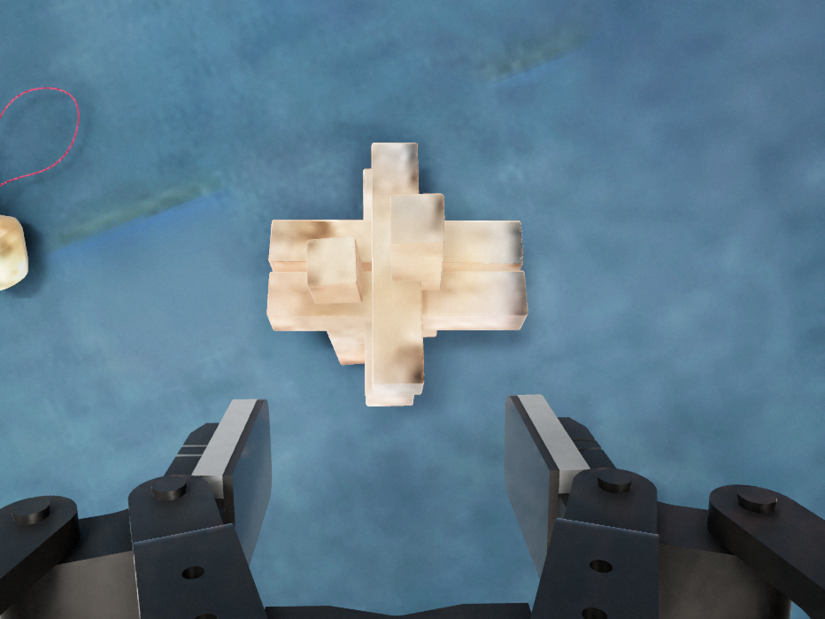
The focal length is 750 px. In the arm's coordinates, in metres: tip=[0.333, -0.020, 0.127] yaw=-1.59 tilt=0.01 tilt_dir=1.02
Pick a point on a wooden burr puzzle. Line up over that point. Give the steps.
Wooden burr puzzle: at (374, 283)
Spot straight below the gripper: (385, 380)
Offset right in the image ≈ -0.002 m
Offset up in the image ≈ 0.023 m
Image right, in the arm's axes = (cos(yaw), sin(yaw)) = (cos(-1.59), sin(-1.59)) = (-0.019, -1.000)
Image up, in the arm's axes = (-sin(yaw), cos(yaw)) = (1.000, -0.019)
Move = offset right × image right + offset up × image up = -0.002 × (-0.019, -1.000) + 0.023 × (1.000, -0.019) = (0.023, 0.002) m
Goal = tip + move = (0.333, -0.020) + (0.023, 0.002) = (0.356, -0.018) m
Distance to move = √(0.023² + 0.002²) = 0.023 m
Lined up before moving (within 0.02 m)? 0.023 ≥ 0.02, so no
